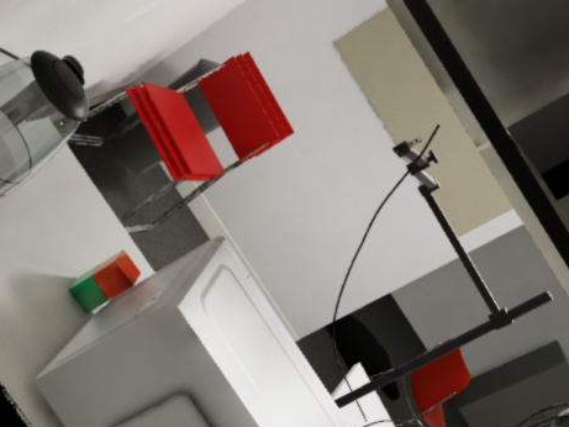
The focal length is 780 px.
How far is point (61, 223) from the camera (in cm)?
133.9
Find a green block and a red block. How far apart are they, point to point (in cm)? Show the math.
Green block: pixel (94, 299), depth: about 124.6 cm
Red block: pixel (111, 275), depth: about 122.5 cm
Offset across the image: about 4.9 cm
Depth offset = 124.6 - 122.5 = 2.1 cm
Distance = sqrt(offset across the image^2 + depth offset^2) = sqrt(4.9^2 + 2.1^2) = 5.3 cm
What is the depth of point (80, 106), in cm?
106.9
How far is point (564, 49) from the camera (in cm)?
101.7
